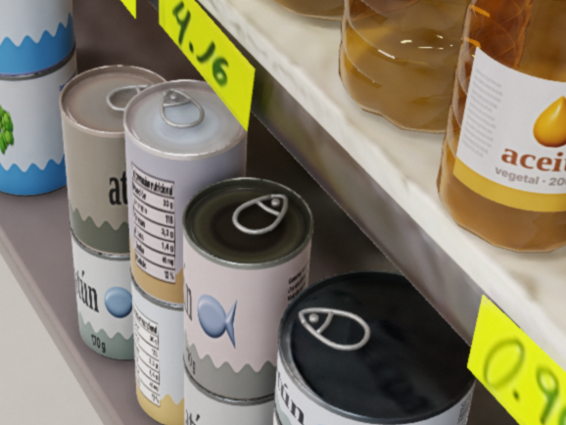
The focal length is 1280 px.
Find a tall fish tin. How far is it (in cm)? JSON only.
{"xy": [257, 274], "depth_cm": 56.6}
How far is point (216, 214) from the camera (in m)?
0.592
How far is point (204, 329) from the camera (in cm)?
59.9
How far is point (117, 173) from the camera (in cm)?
66.5
